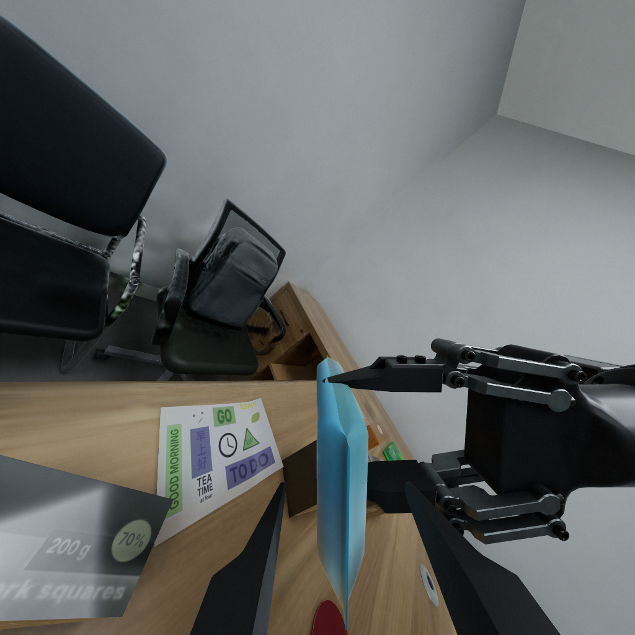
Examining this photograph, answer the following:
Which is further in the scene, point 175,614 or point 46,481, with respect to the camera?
point 175,614

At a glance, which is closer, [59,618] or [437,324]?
[59,618]

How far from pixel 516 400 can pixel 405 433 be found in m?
1.348

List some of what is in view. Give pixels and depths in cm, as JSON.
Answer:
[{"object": "office chair", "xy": [222, 345], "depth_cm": 94.4}, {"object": "visitor chair", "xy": [44, 160], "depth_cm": 58.1}, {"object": "backpack", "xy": [230, 283], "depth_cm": 90.2}, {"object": "white printed paper sheet", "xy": [217, 456], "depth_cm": 31.2}]

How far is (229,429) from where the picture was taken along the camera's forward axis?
35.5 cm

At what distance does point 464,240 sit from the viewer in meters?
1.316

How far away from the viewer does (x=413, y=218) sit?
5.005 ft

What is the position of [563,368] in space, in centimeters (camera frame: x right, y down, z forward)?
(11.3, 2.3, 9.1)

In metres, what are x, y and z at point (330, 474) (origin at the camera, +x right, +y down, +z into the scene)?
(0.004, 0.052, 0.066)

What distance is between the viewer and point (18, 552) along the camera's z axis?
12.3cm

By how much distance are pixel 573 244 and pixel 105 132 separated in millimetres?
2092

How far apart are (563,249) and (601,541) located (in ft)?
4.295

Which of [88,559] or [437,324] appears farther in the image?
[437,324]

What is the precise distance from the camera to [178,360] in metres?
0.722

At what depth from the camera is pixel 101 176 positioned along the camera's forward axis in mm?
663

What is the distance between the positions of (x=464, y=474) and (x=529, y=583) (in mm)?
1499

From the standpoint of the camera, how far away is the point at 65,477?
0.497ft

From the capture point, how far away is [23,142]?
0.545 meters
